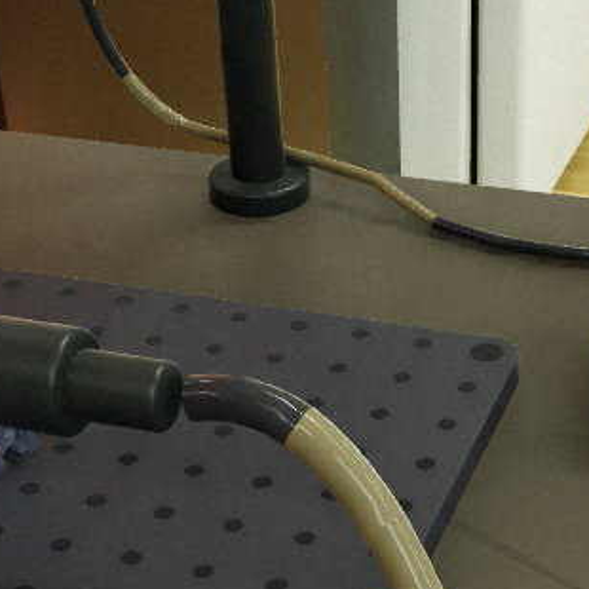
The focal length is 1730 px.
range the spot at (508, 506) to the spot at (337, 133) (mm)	1464
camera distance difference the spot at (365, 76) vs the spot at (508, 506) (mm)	1507
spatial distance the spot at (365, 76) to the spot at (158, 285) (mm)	1387
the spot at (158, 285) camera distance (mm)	744
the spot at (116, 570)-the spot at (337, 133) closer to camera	spot at (116, 570)
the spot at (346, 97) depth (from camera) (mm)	2047
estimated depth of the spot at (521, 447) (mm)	622
